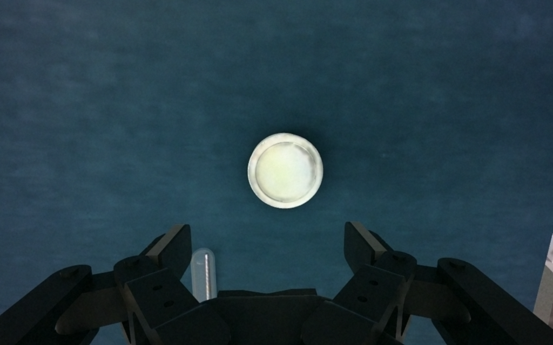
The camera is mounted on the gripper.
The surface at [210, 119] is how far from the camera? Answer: Approx. 221 mm
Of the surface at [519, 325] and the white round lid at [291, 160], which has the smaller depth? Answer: The surface at [519, 325]
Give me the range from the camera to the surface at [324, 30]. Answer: Approx. 212 mm
